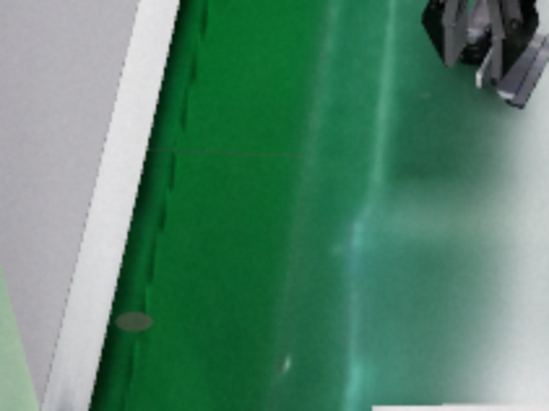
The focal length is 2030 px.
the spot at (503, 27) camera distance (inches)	51
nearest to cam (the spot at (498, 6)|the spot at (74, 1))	spot at (74, 1)
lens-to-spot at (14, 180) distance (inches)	29
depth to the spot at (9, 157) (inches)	29
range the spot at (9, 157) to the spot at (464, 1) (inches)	25
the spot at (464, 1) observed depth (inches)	52
